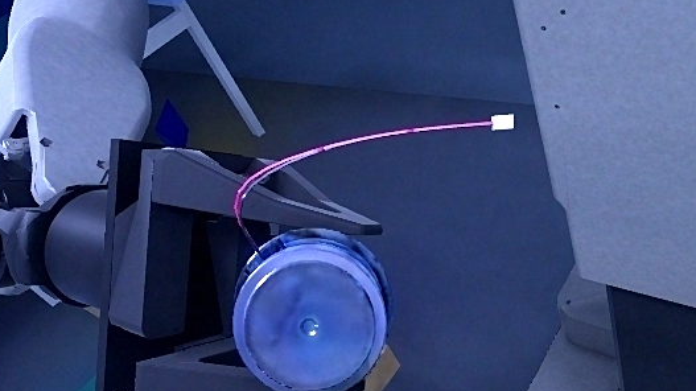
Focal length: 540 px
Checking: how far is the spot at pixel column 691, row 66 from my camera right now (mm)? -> 391 millimeters
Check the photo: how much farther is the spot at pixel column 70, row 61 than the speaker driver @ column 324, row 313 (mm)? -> 196 millimeters
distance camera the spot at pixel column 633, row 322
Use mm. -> 665 millimeters
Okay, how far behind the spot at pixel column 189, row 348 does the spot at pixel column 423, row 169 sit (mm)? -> 1851 millimeters
